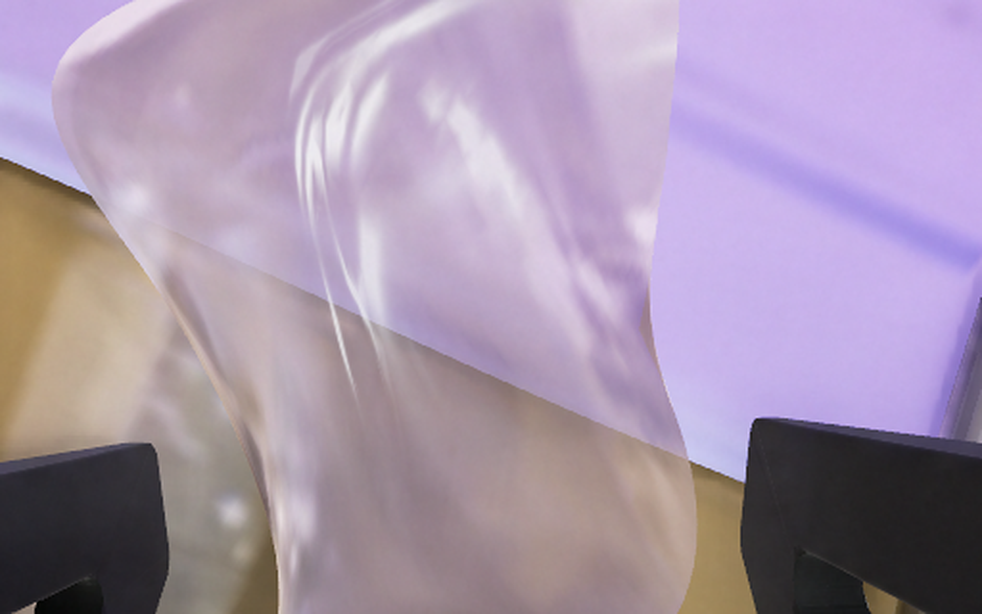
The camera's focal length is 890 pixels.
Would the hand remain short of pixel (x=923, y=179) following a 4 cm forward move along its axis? no
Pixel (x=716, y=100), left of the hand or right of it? right
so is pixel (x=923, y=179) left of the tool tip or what no
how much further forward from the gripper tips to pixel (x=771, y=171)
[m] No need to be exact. about 0.02 m
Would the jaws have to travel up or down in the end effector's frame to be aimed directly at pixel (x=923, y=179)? up
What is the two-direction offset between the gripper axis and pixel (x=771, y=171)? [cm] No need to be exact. 4 cm right and 3 cm up
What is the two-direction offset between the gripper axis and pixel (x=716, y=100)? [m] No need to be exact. 0.03 m right and 0.04 m up
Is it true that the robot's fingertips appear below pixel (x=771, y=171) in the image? yes
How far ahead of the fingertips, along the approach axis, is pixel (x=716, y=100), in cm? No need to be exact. about 2 cm
